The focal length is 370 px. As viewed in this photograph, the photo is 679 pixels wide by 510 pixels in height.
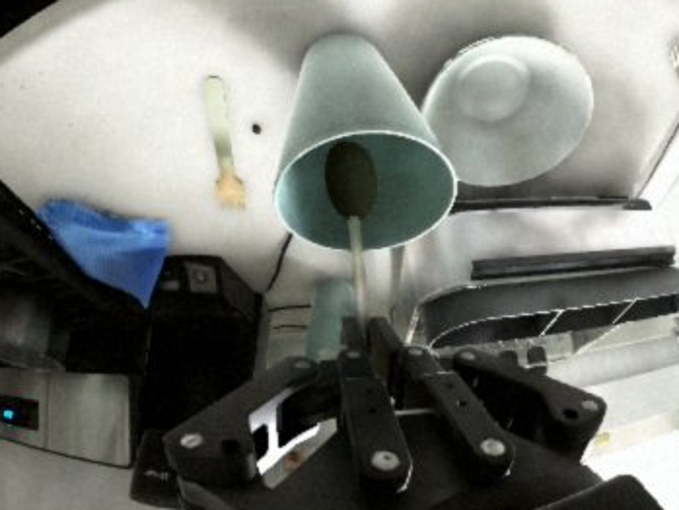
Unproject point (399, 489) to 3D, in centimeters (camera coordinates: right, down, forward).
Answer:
(1.4, 4.6, 6.3)

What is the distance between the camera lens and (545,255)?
266 millimetres

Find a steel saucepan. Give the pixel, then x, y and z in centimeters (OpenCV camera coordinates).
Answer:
(39, 343), at (-41.7, 11.7, 38.3)

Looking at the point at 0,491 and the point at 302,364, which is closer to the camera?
the point at 302,364

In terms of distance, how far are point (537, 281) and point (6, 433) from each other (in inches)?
37.86

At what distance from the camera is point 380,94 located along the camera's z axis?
16.1 centimetres

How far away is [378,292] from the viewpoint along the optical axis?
0.562 metres

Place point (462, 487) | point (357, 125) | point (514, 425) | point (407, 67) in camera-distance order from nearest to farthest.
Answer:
point (462, 487) < point (514, 425) < point (357, 125) < point (407, 67)

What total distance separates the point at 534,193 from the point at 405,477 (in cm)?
38.7

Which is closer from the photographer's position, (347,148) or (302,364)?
(302,364)

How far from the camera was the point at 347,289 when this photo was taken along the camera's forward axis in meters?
0.514

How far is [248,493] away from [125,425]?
58.6 centimetres

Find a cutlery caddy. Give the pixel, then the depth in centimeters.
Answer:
[495,310], 25.5 centimeters

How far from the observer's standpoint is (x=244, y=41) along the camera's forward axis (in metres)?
0.218

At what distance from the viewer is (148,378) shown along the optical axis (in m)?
0.465

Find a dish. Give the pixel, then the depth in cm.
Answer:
(518, 84), 25.1 cm

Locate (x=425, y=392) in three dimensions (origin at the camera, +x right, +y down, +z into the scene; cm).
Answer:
(2.6, 3.9, 10.0)

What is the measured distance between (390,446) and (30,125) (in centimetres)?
36.2

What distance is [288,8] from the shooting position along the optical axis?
0.202 meters

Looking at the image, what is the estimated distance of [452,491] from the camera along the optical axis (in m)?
0.065
